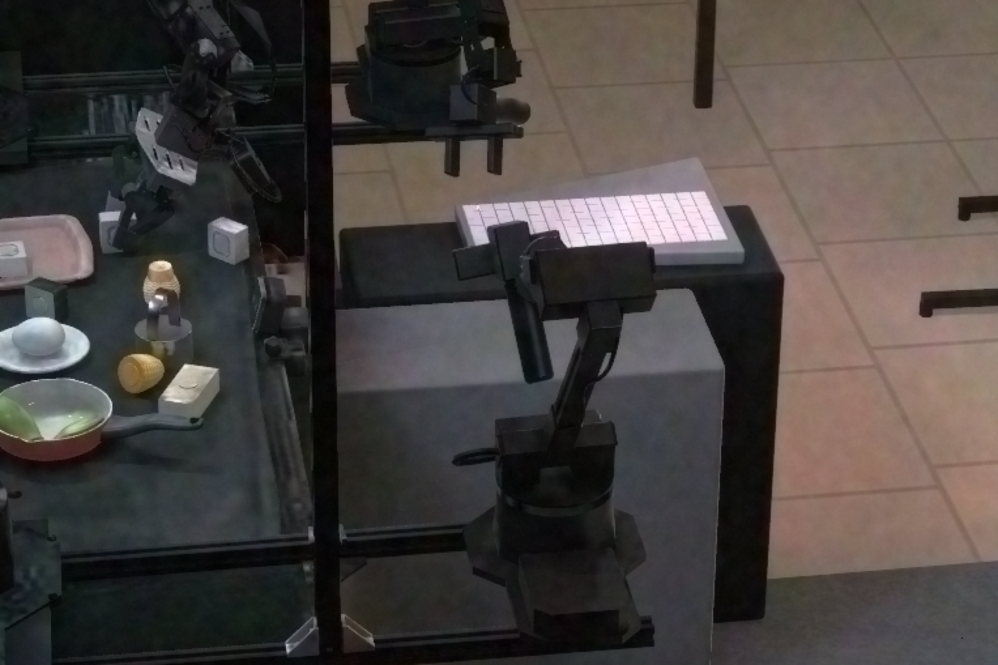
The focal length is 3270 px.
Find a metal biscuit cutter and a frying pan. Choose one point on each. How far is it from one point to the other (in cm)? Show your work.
Metal biscuit cutter: pixel (167, 337), depth ≈ 320.7 cm
Frying pan: pixel (76, 401), depth ≈ 307.8 cm
Gap in the image plane ≈ 9.1 cm
Depth gap = 320.7 − 307.8 = 12.9 cm
Straight-line distance = √(gap in the image plane² + depth gap²) = √(9.1² + 12.9²) = 15.8 cm
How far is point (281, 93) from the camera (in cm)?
381.8
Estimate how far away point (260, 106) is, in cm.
381.8
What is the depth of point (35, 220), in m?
3.42
